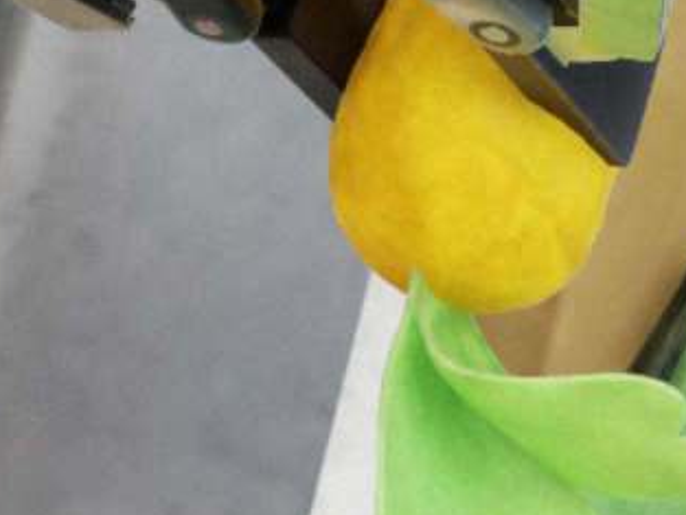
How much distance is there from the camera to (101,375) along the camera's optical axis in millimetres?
1220

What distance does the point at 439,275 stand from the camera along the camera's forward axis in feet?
1.56

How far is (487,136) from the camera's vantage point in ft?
1.53

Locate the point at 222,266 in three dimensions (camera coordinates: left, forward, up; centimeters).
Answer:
(4.2, 123.2, -0.3)

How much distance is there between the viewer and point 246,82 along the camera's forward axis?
4.119 ft

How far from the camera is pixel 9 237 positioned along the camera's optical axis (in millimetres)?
1238

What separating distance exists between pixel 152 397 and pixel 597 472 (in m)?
0.75

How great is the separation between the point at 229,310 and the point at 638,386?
780 mm

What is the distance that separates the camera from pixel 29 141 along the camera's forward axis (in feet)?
4.10

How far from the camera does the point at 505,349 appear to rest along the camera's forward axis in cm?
70.4

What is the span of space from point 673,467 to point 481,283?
3.6cm

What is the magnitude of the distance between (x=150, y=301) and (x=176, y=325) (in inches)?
0.50

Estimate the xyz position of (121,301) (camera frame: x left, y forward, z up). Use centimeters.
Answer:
(7.6, 122.9, -1.5)

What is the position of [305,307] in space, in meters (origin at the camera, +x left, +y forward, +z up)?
(0.013, 1.226, -0.017)

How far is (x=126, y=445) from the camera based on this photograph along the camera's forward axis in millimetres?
1211

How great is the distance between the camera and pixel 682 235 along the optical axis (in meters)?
0.71

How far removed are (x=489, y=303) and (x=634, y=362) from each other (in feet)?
0.71

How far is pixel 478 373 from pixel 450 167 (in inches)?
1.07
